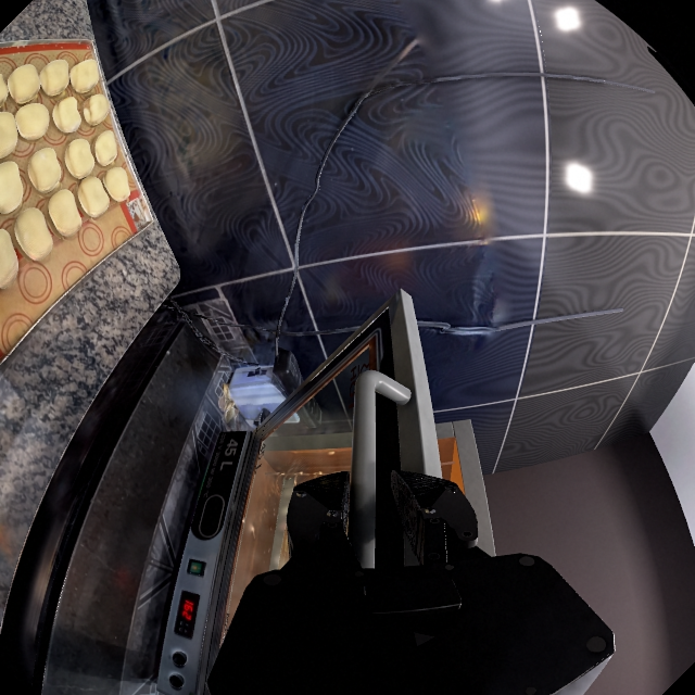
> So how far away from us is the spot at (466, 373) in this picture?
27.5 inches.
> Which is further into the scene, the grey oven at (189, 646) or the spot at (558, 536)?
The more distant is the spot at (558, 536).
> What's the distance to the spot at (61, 180) from the camera position?
I'd say 9.9 inches.
> Need depth of the spot at (289, 238) from the camera.
20.1 inches, roughly.
> Estimate how far the grey oven at (189, 646) lies from the spot at (289, 238) in the physical scene.
Just about 26.0 inches.
> I want to know how far the spot at (32, 357) is from the spot at (61, 180).
Around 8.7 inches.
